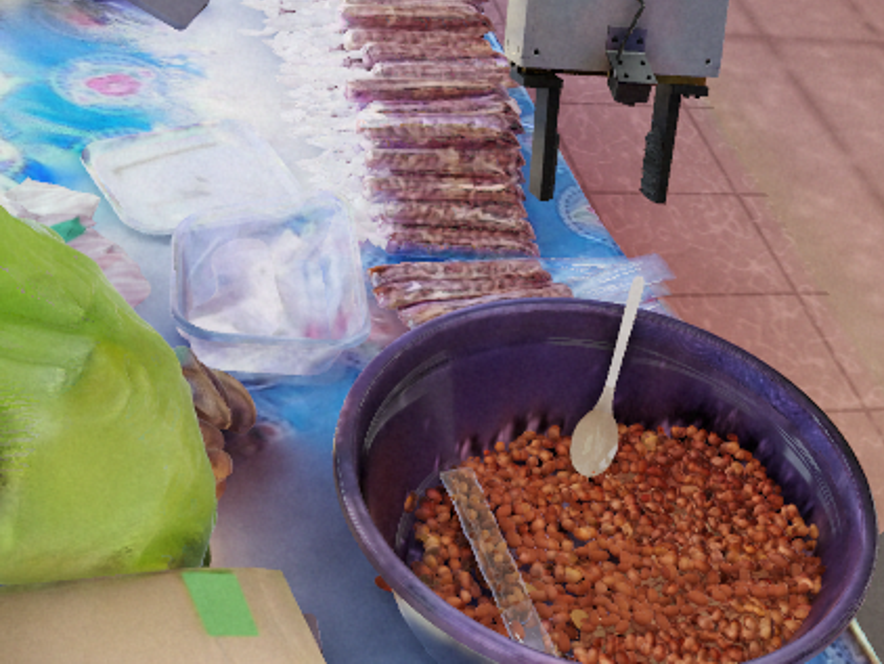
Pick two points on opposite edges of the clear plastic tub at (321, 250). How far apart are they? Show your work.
Physical size ≈ 14.3 cm
Edge pixels: (169, 305), (362, 274)
Size in the image = sqrt((362 - 169)^2 + (305 - 274)^2) = 195 px
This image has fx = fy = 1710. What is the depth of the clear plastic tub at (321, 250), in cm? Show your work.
Distance = focal length * physical size / size in the image = 1710 * 14.3 / 195 = 125.4 cm
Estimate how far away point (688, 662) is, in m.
1.046
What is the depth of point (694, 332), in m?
1.212
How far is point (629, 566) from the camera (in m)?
1.120
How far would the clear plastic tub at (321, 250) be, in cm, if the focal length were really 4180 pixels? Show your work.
Distance = focal length * physical size / size in the image = 4180 * 14.3 / 195 = 306.5 cm
